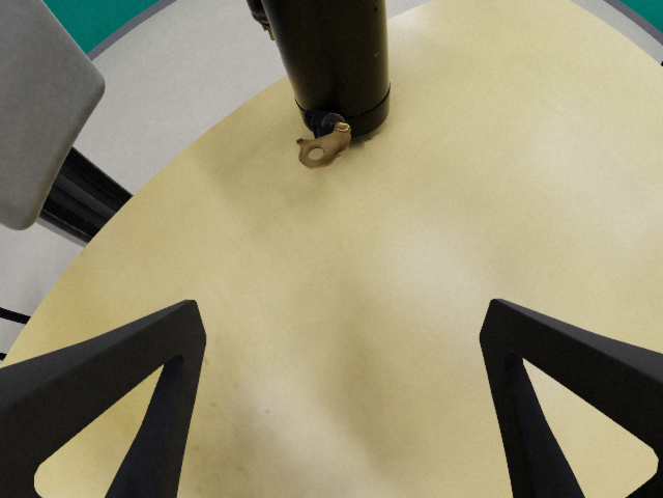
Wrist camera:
The spot at (x=409, y=199) is how far from the black motor housing located at (x=339, y=86)?
[a] 1.8 in [b] 3.0 in
=> [b]
I'd like the distance from the camera to the black motor housing located at (x=339, y=86).
[a] 3.9 in [b] 6.0 in
=> [b]
How far into the scene is the spot at (x=420, y=443), counting from the camera?
[a] 5.3 in [b] 2.6 in [c] 1.3 in
=> [a]
Give an estimate of the distance between the spot at (x=578, y=16) and the spot at (x=62, y=327).
[a] 26.3 in [b] 12.8 in
=> [a]
